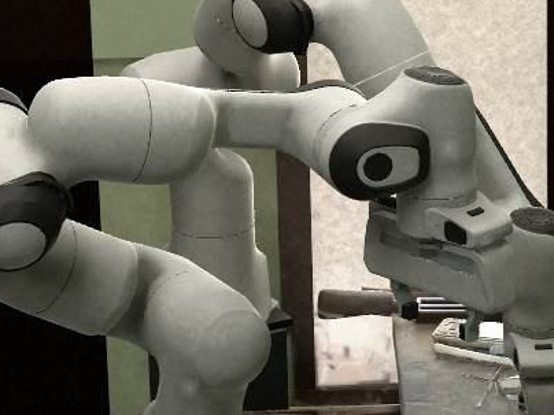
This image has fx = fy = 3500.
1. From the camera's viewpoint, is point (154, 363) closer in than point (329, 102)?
No
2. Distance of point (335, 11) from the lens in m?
4.24
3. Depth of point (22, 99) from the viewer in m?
4.88
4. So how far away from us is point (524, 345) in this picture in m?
4.20
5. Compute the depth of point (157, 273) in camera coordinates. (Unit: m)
3.84
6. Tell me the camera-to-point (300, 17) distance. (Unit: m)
4.25
